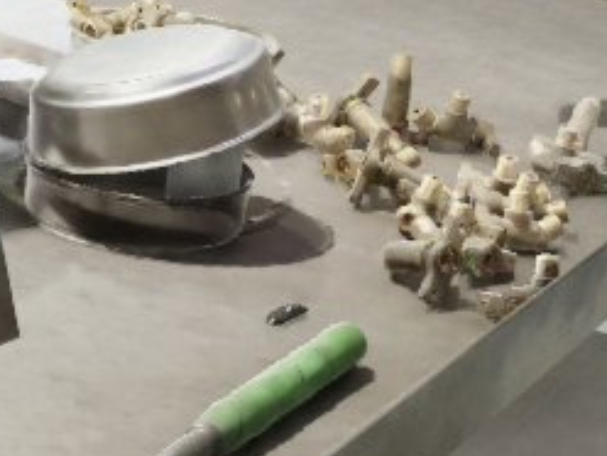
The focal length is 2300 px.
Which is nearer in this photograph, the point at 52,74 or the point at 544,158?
the point at 52,74

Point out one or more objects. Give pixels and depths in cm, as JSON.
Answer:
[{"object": "deep metal cover", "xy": [187, 87], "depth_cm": 89.0}]

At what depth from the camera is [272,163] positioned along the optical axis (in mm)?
1053

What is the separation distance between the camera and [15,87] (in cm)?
103.6

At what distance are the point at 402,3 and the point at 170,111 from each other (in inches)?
22.58

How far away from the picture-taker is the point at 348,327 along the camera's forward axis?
805 mm

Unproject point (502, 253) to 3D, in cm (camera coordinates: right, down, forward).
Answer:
(8.1, 1.0, 93.3)

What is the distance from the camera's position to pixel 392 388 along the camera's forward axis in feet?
2.624

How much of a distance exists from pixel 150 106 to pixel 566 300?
0.576ft

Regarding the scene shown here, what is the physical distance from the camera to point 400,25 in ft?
4.517

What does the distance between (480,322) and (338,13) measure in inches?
21.07

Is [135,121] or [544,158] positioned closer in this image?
[135,121]

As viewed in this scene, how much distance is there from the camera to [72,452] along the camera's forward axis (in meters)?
0.710

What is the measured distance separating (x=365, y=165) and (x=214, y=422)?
0.995 feet

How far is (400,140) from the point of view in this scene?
1.079 m

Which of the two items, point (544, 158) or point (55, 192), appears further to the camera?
point (544, 158)

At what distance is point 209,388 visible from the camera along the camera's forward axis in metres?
0.777

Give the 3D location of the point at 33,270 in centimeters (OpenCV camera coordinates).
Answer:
(-10.2, 1.6, 86.7)
